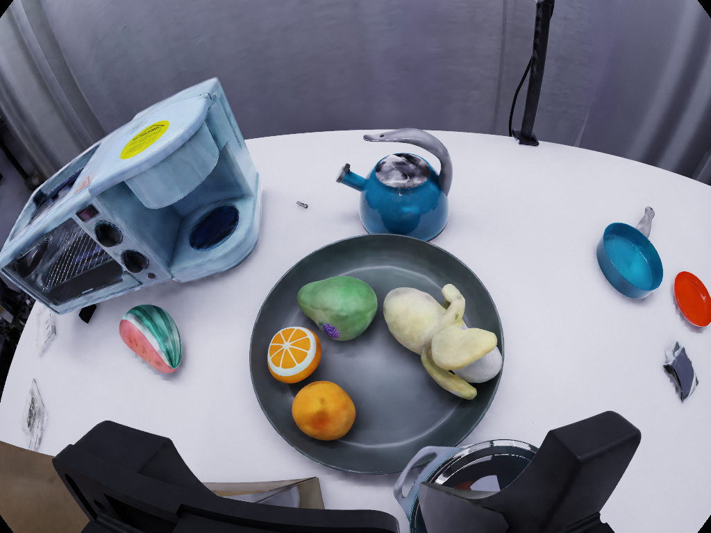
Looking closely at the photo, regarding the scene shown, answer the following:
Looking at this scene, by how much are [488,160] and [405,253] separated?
0.253 m

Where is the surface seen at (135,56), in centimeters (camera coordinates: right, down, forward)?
(-88.5, -84.5, 75.7)

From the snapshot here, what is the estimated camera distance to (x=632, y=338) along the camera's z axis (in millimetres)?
246

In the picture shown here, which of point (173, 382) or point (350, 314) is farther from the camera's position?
point (173, 382)

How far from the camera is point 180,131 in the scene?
0.751 ft

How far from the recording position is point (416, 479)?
16.2 cm

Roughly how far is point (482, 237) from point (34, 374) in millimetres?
873

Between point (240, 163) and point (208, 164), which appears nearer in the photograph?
point (208, 164)

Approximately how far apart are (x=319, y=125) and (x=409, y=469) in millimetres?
1142

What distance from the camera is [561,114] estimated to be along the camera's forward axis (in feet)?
2.680

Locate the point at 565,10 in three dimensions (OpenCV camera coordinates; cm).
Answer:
(63.9, -77.9, 50.4)

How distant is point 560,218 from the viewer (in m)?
0.359

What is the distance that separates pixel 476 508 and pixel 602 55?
122.1cm

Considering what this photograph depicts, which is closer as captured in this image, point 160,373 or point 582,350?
point 582,350

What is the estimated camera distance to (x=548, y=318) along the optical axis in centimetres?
28.6

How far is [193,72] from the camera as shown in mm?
866

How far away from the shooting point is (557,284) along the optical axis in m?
0.306
